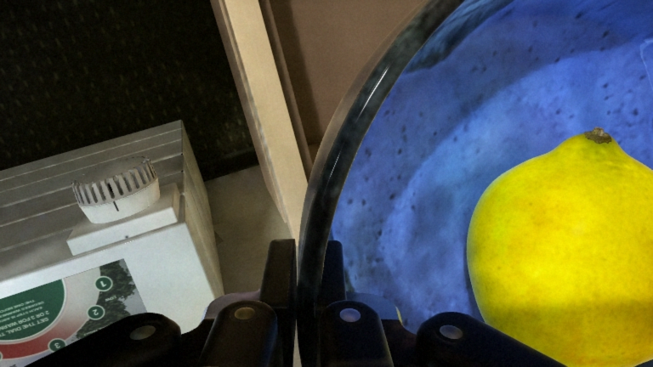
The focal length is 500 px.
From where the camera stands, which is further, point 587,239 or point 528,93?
point 528,93

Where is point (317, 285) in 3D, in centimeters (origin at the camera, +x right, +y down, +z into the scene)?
(-0.2, 2.2, 10.8)

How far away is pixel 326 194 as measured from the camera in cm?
10.3

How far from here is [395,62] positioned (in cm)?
10.1

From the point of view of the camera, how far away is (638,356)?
0.449ft

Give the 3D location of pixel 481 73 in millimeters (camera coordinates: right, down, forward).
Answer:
(52, -37, 167)

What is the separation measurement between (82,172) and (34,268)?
25.6cm

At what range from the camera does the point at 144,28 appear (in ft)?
2.817

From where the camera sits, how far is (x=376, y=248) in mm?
171

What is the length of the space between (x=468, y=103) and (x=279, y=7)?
10.31 inches

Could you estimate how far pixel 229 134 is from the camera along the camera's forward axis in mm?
950

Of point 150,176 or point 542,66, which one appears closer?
point 542,66

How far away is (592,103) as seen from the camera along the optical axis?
184 millimetres

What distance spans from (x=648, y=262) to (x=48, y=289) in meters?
0.365

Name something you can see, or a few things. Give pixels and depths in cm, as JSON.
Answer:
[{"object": "thermostat knob", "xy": [127, 180], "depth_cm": 36.5}]

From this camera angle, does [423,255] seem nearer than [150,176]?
Yes

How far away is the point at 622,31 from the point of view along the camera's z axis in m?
0.170

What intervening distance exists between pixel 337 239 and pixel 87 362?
0.296 ft
